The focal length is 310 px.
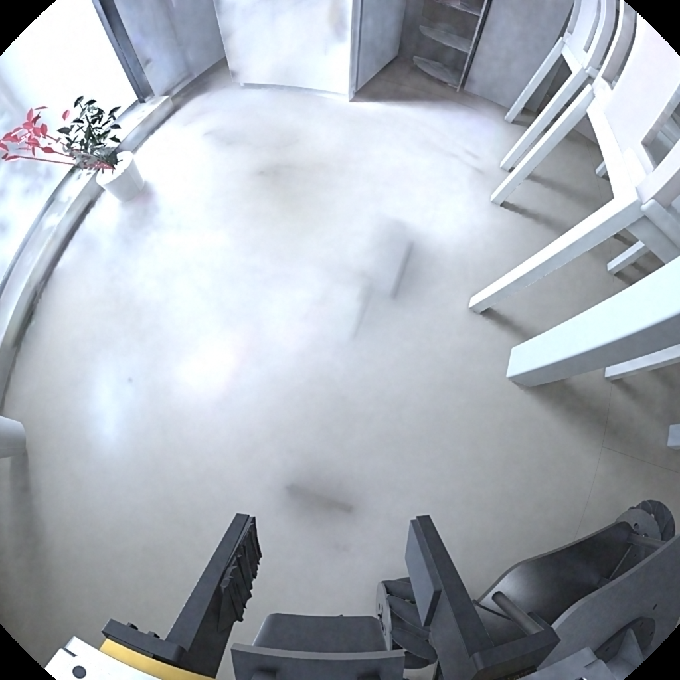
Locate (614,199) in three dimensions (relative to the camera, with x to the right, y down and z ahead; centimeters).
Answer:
(33.6, -17.2, 23.7)

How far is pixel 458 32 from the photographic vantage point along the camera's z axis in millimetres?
724

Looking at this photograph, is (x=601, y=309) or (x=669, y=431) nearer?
(x=601, y=309)

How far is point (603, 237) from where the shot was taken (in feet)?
0.902

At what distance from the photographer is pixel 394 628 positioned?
294 mm

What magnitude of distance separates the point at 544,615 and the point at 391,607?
0.307 meters

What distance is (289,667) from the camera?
0.027m

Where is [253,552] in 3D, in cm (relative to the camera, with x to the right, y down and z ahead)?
(-4.0, 9.7, 11.2)

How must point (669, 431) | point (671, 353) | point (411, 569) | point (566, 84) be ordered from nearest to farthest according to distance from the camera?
point (411, 569), point (671, 353), point (566, 84), point (669, 431)

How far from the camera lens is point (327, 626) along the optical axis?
0.039 meters

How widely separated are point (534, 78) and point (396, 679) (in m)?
1.272

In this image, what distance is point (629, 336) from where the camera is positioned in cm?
25.6

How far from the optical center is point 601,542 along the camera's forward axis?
1.080 feet

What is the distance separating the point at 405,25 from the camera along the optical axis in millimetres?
774

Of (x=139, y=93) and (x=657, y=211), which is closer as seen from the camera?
(x=657, y=211)

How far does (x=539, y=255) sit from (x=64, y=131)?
103.1 centimetres

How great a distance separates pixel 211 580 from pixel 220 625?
18 mm
